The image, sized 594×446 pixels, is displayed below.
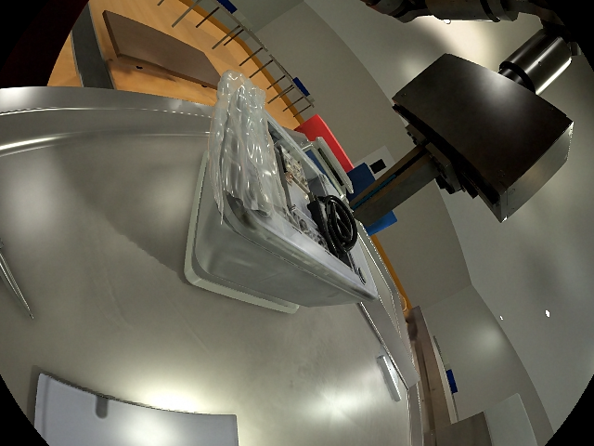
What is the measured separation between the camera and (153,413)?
0.098 metres

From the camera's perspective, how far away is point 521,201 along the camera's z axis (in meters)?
0.101

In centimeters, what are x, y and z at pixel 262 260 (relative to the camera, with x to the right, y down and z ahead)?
(-2.7, 2.9, 17.5)

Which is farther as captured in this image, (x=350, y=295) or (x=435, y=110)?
(x=350, y=295)

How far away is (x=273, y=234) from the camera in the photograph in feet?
0.485

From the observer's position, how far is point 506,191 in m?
0.090

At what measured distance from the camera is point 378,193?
174 millimetres

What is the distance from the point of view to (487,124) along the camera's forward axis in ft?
0.346

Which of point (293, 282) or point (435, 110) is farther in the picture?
point (293, 282)

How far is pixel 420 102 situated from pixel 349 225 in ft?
0.574

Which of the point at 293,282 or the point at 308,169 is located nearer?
the point at 293,282

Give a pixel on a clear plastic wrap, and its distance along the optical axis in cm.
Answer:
(242, 124), 16.3 cm

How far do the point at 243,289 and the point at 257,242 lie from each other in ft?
0.422

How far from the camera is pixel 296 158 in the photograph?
0.358 meters

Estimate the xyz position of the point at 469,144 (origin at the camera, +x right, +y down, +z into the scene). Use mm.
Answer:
(113, -51, 114)

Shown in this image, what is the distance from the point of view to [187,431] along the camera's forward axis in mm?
109

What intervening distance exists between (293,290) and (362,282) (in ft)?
0.313

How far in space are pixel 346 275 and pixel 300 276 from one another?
57 millimetres
